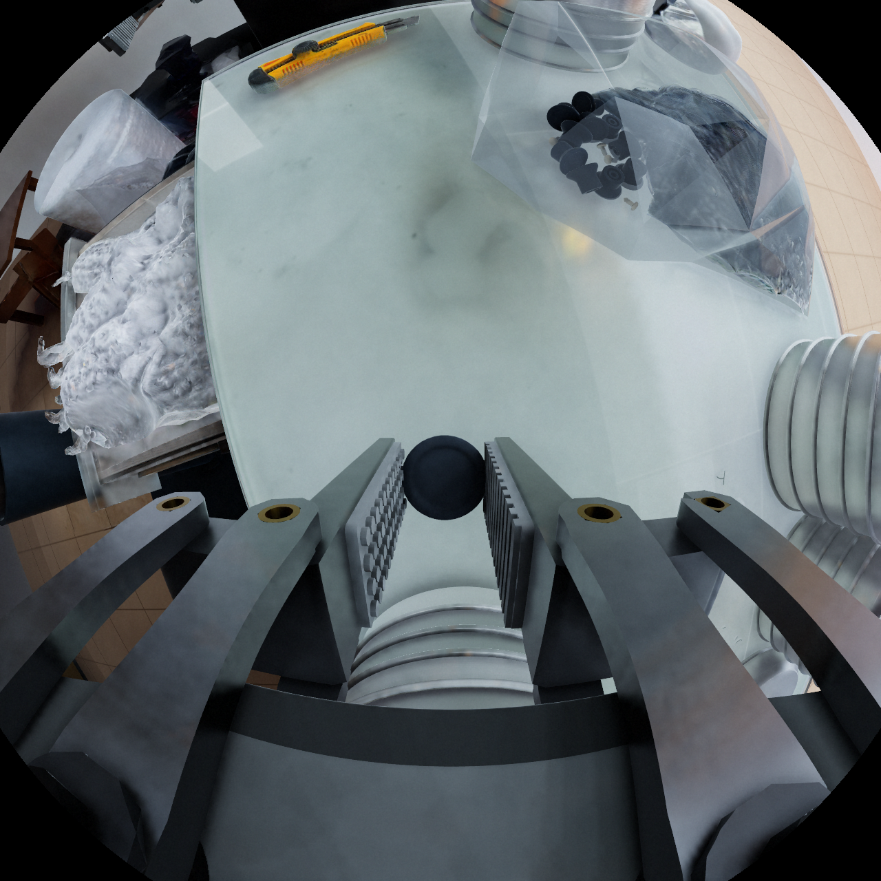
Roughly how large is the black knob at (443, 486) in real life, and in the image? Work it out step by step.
Physical size ≈ 2.5 cm
Edge pixels: (443, 434), (443, 520)
Size in the image = 520 − 434 = 86 px
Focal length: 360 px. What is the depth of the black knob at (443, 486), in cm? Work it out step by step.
Distance from the camera = focal length × physical size / size in the image = 360 × 2.5 / 86 = 10.5 cm
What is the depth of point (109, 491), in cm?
32.1
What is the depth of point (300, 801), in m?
0.013
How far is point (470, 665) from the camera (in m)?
0.140
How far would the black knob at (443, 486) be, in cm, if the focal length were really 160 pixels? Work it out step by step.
Distance from the camera = focal length × physical size / size in the image = 160 × 2.5 / 86 = 4.7 cm
